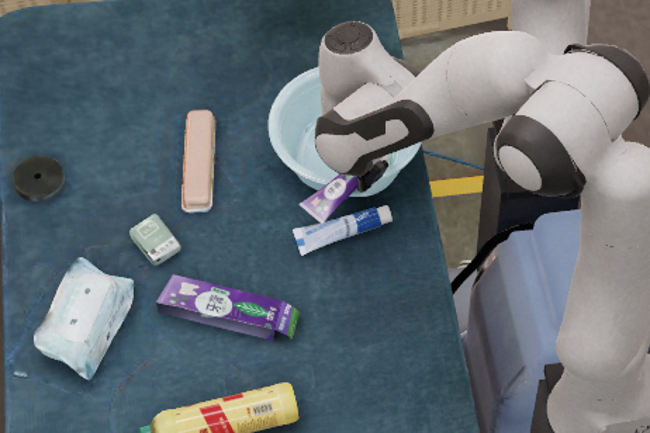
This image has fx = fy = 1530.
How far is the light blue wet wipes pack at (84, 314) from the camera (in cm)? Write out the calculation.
Actual span ≈ 15.2 cm
Edges: (61, 361), (106, 274)
Span in the image = √((106 - 61)² + (361 - 274)²) = 98 px
Depth = focal length · actual span / span in the image = 1530 · 15.2 / 98 = 237.3 cm
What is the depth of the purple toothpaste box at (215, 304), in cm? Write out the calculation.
Actual span ≈ 21.7 cm
Edges: (162, 292), (295, 324)
Span in the image = √((295 - 162)² + (324 - 292)²) = 137 px
Depth = focal length · actual span / span in the image = 1530 · 21.7 / 137 = 242.3 cm
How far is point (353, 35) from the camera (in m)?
2.133
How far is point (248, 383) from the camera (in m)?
2.363
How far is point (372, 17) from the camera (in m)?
2.787
